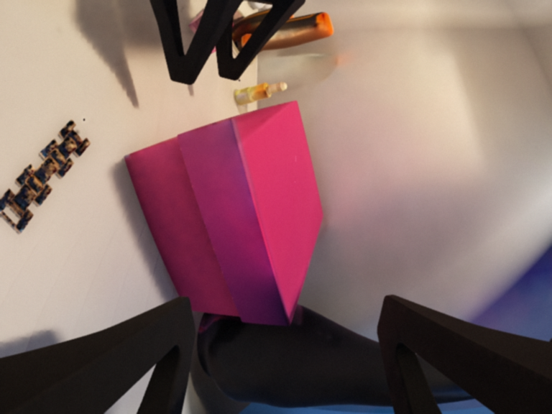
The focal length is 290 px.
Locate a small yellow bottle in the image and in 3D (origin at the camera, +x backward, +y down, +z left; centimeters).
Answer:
[257,90], at (-25.2, -10.9, 1.7)

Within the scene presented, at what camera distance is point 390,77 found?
25.0cm

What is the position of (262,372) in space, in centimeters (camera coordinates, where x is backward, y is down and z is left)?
(-15.0, 9.8, 0.8)

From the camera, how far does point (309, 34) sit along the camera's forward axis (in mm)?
245

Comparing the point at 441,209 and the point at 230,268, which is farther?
the point at 441,209

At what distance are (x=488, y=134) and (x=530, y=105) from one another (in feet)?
0.214

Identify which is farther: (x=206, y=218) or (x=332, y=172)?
(x=332, y=172)

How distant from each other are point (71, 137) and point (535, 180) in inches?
13.22

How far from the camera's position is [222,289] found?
15.3 cm

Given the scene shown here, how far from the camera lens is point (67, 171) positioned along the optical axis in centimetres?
10.4

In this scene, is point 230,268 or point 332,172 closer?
point 230,268

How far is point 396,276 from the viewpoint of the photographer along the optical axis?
0.223 metres

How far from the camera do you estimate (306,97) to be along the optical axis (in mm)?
284

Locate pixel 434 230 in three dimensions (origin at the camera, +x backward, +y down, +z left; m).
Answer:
(-0.216, 0.020, -0.134)

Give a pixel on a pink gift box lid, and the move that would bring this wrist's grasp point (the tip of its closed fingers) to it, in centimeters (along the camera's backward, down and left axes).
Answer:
(241, 157), offset (-3.7, -5.2, 1.8)

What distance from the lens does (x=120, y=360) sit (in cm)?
3.7

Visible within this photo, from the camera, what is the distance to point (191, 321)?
0.076 metres

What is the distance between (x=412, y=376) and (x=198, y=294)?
0.133 metres

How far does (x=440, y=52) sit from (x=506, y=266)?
217mm
